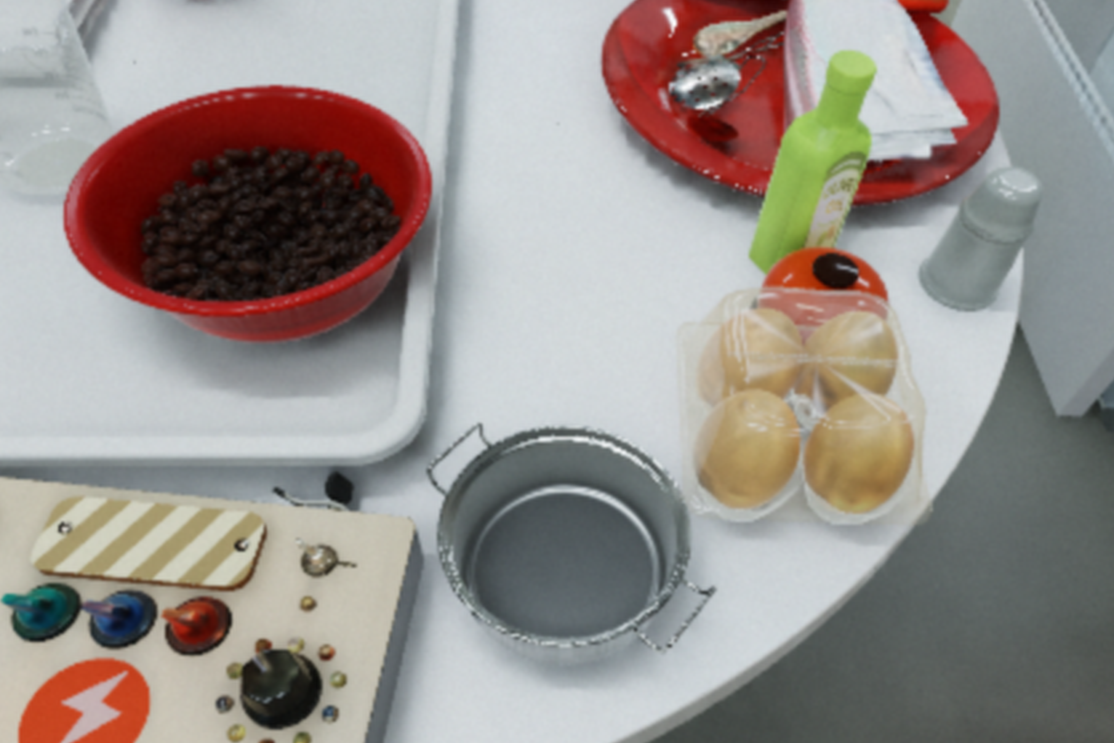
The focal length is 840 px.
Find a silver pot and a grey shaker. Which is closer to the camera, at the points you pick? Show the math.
Silver pot: at (579, 501), depth ≈ 37.9 cm
Grey shaker: at (944, 272), depth ≈ 45.3 cm
Depths: 37.9 < 45.3
Closer to the camera: silver pot
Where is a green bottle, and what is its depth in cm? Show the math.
Location: (787, 222)
Edges: (778, 149), (860, 181)
Apparent span = √((860 - 778)² + (181 - 149)²) = 88 px
True span ≈ 4.5 cm
Depth = focal length × true span / apparent span = 840 × 4.5 / 88 = 43.0 cm
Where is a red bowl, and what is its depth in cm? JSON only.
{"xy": [97, 206], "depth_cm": 38.8}
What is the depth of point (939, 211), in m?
0.509
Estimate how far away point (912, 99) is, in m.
0.496
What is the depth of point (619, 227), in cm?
48.2
